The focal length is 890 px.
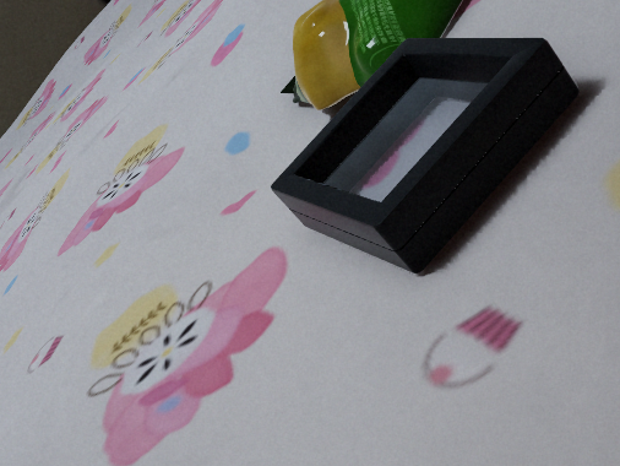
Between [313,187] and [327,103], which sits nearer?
[313,187]

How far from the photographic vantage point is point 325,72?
0.375 meters

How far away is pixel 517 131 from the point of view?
0.244 metres

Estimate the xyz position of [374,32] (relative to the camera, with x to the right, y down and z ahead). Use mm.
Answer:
(24, -77, 346)

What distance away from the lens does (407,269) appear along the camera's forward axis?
0.242 m

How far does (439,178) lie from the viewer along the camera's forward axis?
0.236 meters

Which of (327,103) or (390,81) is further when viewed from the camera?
(327,103)

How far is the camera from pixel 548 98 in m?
0.247

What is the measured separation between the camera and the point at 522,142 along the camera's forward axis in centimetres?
24.6

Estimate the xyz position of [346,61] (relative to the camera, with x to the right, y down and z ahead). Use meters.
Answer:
(0.014, -0.070, 0.368)

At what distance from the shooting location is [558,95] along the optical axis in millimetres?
248

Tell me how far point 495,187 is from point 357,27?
0.456 ft

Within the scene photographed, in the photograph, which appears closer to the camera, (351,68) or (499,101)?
(499,101)

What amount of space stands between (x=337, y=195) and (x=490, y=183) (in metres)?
0.042

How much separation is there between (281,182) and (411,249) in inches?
2.56

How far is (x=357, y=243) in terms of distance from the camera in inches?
10.29

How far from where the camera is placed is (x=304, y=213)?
11.11 inches

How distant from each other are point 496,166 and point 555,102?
24 millimetres

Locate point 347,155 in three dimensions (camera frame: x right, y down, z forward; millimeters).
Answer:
(12, -25, 292)

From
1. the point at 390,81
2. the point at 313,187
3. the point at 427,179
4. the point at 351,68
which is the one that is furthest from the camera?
the point at 351,68

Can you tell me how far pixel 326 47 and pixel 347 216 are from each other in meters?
0.145

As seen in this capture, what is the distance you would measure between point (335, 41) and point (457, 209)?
0.150 metres

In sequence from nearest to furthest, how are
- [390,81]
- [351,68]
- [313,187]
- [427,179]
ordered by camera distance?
1. [427,179]
2. [313,187]
3. [390,81]
4. [351,68]
